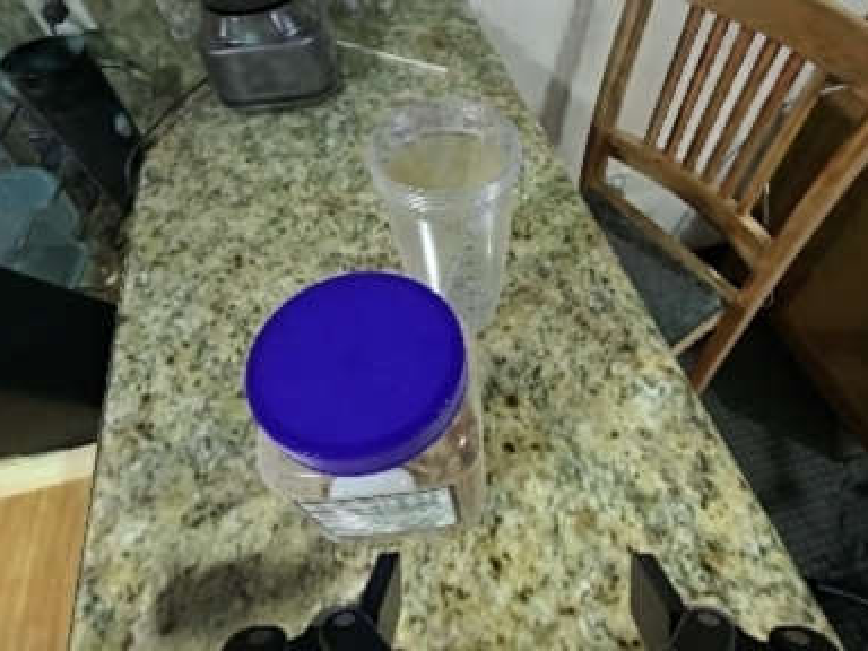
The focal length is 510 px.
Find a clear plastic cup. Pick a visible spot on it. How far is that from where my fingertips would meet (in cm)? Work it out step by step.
Where the fingertips would meet: pixel (513, 563), depth ≈ 18.2 cm
Clear plastic cup: pixel (466, 157), depth ≈ 40.2 cm
Forward = object depth − fingertip depth = 40.2 − 18.2 = 22.0 cm
Right of the fingertips ≈ -2.3 cm
Down from the fingertips ≈ -21.7 cm
Total distance = √(forward² + right² + down²) = √(22.0² + (-2.3)² + (-21.7)²) = 31.0 cm
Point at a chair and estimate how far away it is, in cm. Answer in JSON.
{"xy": [835, 30], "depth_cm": 66.8}
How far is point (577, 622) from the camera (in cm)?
34.5
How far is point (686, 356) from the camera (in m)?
1.58
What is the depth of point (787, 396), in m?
1.50
